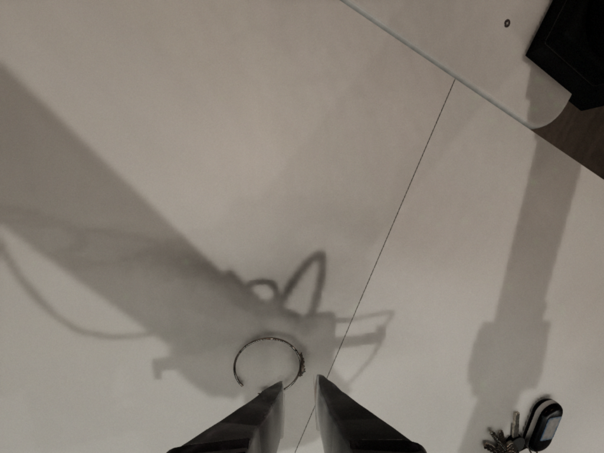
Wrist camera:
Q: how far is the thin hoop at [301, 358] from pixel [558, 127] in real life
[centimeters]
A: Somewhere around 184.2 centimeters.
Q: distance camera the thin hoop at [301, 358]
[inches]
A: Roughly 6.2 inches.
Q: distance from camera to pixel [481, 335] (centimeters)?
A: Close to 20.6 centimeters.
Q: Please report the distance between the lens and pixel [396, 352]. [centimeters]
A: 18.7 centimeters or so.
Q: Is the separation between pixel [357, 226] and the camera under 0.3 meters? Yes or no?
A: Yes
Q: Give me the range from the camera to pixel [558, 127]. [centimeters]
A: About 110.6 centimeters from the camera.
